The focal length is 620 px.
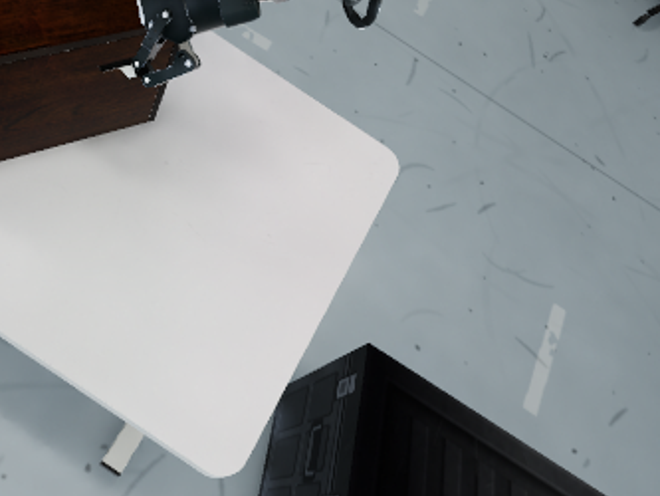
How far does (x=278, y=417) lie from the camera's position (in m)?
1.537

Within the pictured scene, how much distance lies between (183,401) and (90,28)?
1.472 feet

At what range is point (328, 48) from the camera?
2.202 m

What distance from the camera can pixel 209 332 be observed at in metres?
0.786

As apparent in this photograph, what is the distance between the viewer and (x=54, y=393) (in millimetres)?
1337

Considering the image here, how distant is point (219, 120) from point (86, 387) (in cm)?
45.2

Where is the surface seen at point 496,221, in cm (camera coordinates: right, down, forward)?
(50.9, -8.6, 220.3)

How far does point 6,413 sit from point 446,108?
1759mm

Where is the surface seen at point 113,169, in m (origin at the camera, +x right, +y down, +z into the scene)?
(-0.299, -0.109, 0.816)

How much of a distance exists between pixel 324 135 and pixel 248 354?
1.279 ft

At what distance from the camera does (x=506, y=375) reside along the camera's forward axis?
195.8cm

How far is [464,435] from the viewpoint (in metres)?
1.264

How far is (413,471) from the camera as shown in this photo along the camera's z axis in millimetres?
1183

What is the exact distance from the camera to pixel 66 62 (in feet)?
2.128

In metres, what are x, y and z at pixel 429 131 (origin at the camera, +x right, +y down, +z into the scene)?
(0.309, -0.392, 2.243)

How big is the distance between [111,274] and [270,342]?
227 mm

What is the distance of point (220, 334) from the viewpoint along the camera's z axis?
793 millimetres
